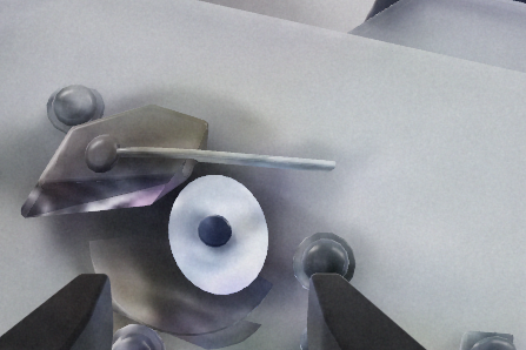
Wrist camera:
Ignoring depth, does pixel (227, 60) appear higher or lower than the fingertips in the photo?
higher
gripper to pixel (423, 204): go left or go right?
right
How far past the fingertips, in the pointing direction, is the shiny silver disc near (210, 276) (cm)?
1.7 centimeters
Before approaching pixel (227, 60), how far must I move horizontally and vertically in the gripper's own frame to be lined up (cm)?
right by 0.3 centimeters, up by 2.1 centimeters
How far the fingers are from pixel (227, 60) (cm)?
6.0 centimeters
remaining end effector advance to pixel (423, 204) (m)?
0.037 meters
